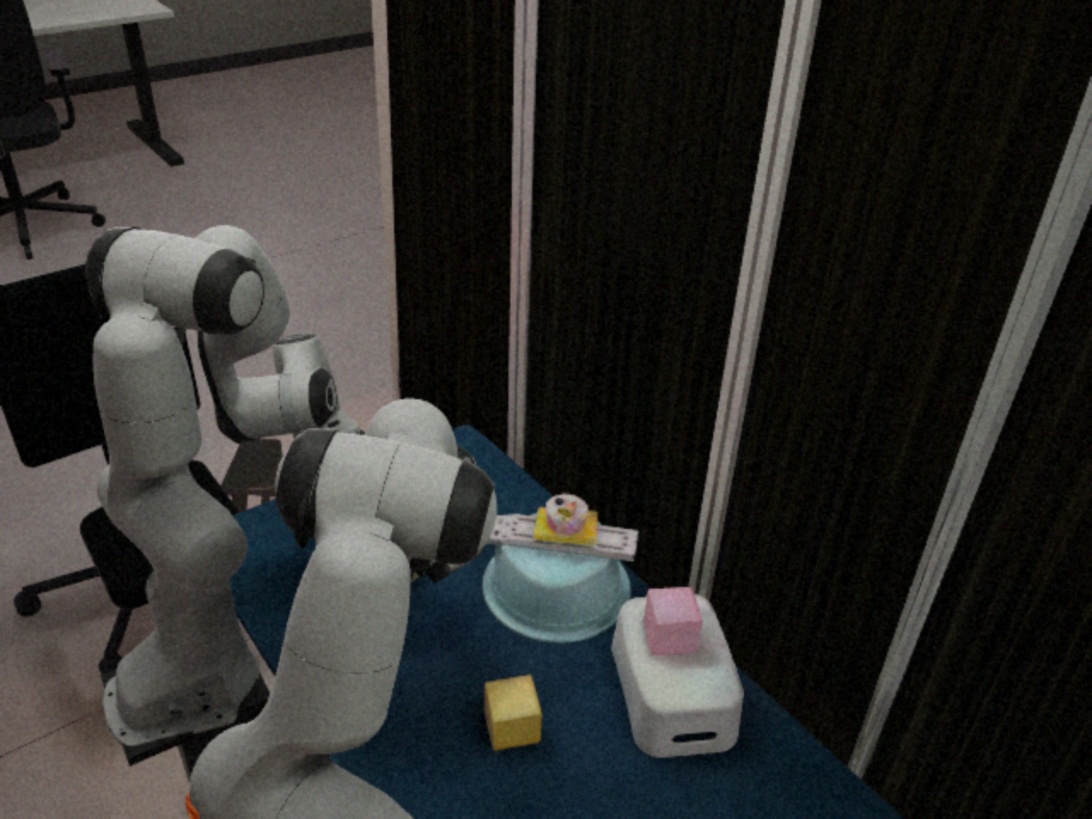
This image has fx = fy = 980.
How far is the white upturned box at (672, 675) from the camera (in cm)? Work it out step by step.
Actual size ≈ 17.2 cm
Edges: (622, 688), (733, 661)
Size in the image = √((733 − 622)² + (688 − 661)²) = 114 px
Distance = focal length × actual size ÷ size in the image = 980 × 17.2 ÷ 114 = 147.9 cm
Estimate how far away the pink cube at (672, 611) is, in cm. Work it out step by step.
Actual size ≈ 9.4 cm
Edges: (671, 588), (675, 653)
Size in the image = √((675 − 671)² + (653 − 588)²) = 65 px
Distance = focal length × actual size ÷ size in the image = 980 × 9.4 ÷ 65 = 141.7 cm
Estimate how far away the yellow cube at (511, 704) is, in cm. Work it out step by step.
Actual size ≈ 9.5 cm
Edges: (507, 679), (519, 745)
Size in the image = √((519 − 507)² + (745 − 679)²) = 67 px
Distance = focal length × actual size ÷ size in the image = 980 × 9.5 ÷ 67 = 139.0 cm
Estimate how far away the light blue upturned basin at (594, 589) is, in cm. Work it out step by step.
Actual size ≈ 14.4 cm
Edges: (550, 641), (561, 553)
Size in the image = √((561 − 550)² + (641 − 553)²) = 89 px
Distance = focal length × actual size ÷ size in the image = 980 × 14.4 ÷ 89 = 158.6 cm
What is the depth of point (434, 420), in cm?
104.1
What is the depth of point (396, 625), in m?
0.894
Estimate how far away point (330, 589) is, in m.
0.866
